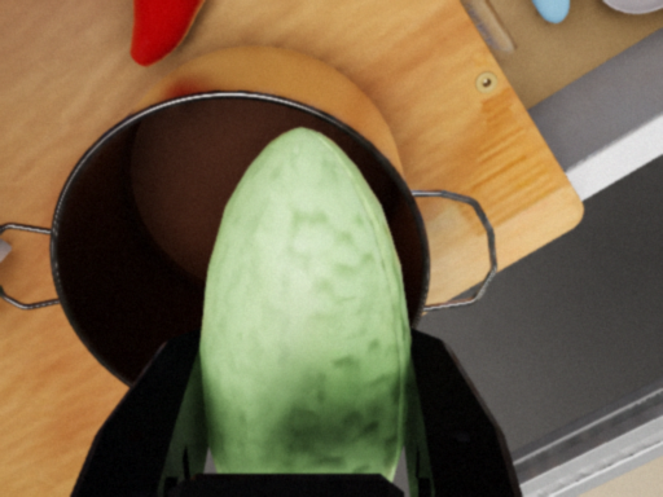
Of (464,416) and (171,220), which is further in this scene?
(171,220)

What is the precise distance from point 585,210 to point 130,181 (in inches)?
36.60

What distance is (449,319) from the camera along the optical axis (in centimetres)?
116.3

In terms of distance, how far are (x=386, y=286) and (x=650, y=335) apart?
1.150 m

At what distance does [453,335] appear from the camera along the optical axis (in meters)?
1.177

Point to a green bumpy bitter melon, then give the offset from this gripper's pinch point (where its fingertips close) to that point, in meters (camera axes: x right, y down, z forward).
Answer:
[293,328], offset (-0.001, -0.013, -0.034)

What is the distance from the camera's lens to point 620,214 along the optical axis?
3.544ft

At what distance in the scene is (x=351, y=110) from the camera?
0.661ft

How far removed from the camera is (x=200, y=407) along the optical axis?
0.509 ft

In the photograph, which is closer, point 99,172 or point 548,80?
point 99,172

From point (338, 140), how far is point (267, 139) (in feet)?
0.077

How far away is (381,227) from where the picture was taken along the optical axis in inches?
5.62

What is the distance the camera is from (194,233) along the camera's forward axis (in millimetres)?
264

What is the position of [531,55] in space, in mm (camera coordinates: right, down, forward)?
(85, -83, 323)

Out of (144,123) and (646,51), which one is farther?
(646,51)

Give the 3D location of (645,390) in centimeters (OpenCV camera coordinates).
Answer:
(13.0, 5.9, 31.3)

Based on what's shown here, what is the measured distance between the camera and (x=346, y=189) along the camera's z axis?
0.453 feet

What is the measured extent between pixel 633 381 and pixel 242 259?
1.208m
